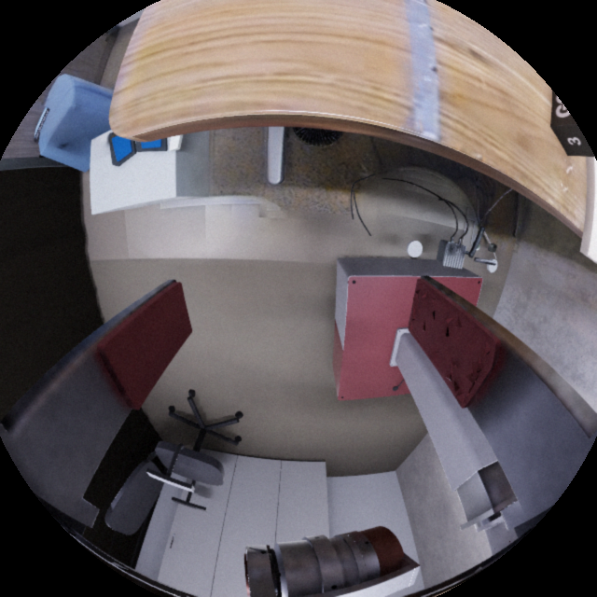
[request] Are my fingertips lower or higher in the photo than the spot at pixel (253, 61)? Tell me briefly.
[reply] In the photo, the fingertips appear lower than the spot at pixel (253, 61).
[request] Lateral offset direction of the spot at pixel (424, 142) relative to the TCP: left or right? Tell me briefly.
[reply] Should be right.
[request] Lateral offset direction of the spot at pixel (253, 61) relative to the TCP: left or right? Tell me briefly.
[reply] Should be left.
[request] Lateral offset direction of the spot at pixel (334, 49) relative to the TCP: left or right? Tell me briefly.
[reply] Should be right.
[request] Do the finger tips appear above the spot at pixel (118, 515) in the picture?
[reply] Yes.
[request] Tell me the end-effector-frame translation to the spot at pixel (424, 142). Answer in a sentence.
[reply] Shift 79 mm to the right, 83 mm up and 62 mm forward.
